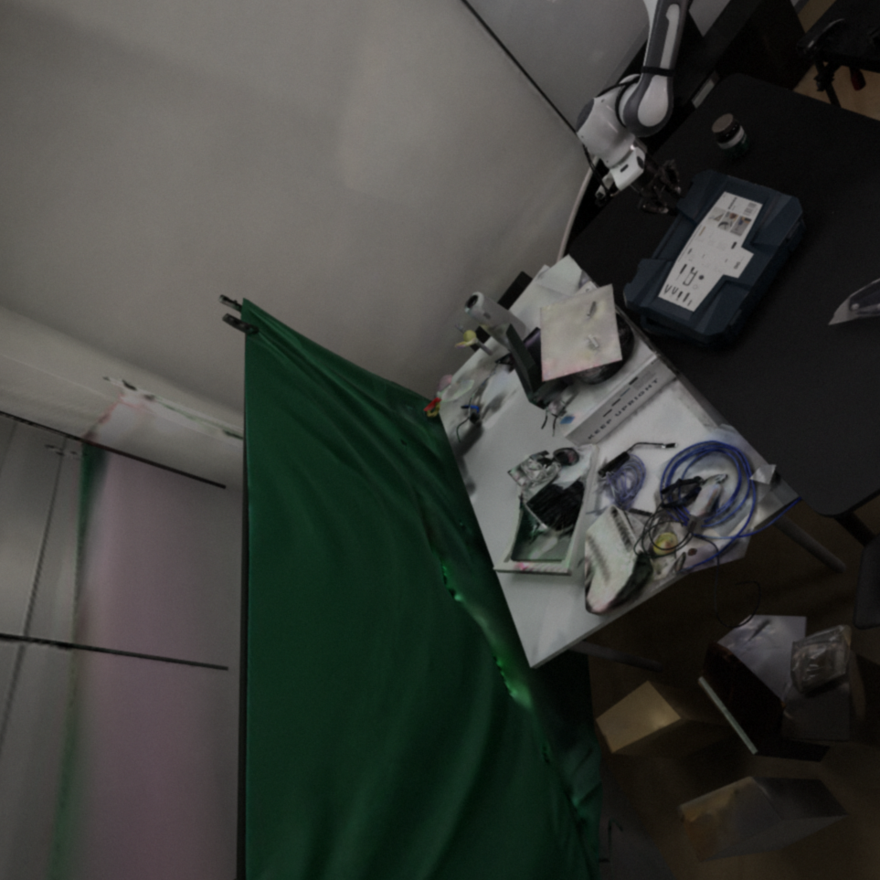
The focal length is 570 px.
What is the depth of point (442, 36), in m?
2.147
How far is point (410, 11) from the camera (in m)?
2.069
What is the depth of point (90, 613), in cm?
162.0
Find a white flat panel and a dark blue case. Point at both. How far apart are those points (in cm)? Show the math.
White flat panel: pixel (577, 347), depth ≈ 157.1 cm
Dark blue case: pixel (721, 259), depth ≈ 138.6 cm
Offset in the image plane ≈ 34.7 cm
Depth offset = 157.1 - 138.6 = 18.5 cm
Straight-line distance = √(offset in the image plane² + depth offset²) = √(34.7² + 18.5²) = 39.3 cm
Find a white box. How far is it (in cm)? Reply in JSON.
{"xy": [585, 403], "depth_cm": 161.1}
